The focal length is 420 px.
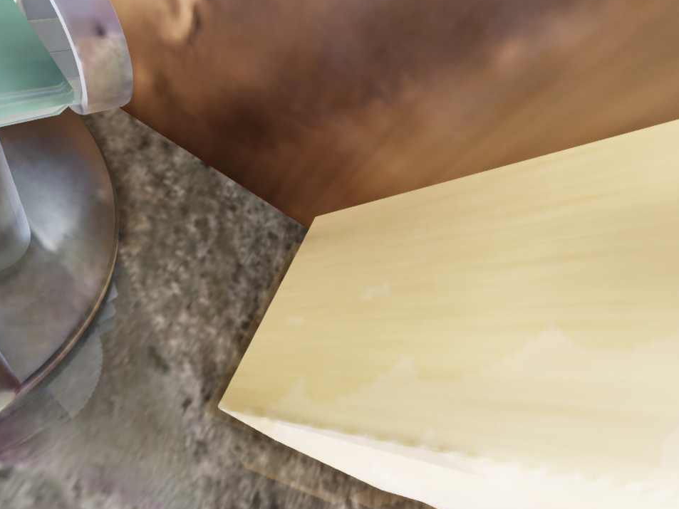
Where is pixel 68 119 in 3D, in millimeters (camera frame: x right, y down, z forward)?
(-116, -57, 184)

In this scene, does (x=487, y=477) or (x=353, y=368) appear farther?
(x=353, y=368)

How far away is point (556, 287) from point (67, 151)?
0.191 metres

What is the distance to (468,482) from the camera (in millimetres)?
118

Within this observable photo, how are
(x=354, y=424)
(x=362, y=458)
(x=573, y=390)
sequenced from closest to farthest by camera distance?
(x=573, y=390), (x=354, y=424), (x=362, y=458)

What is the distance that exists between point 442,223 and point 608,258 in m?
0.060

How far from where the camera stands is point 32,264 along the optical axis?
0.156 m

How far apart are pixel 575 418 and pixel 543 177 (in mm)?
84

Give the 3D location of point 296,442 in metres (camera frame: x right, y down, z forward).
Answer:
(-0.017, 0.077, 0.168)

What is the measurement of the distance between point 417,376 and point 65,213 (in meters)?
0.148

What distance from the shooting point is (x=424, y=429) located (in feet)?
0.353

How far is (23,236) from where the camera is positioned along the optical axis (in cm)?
14.7

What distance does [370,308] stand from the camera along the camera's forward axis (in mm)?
151

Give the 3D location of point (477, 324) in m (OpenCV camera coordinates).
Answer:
(0.040, 0.020, 0.119)

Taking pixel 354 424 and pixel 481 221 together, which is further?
pixel 481 221

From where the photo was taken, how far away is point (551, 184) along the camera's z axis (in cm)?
13.9

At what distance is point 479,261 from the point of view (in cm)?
13.5

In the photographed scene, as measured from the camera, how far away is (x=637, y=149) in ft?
0.416

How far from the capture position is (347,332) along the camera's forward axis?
0.150 m

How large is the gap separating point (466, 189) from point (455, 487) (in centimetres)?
10.6

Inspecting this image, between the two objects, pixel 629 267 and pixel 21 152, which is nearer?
pixel 629 267

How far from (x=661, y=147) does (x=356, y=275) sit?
4.20 inches

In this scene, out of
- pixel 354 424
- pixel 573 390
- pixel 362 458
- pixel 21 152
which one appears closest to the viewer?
pixel 573 390
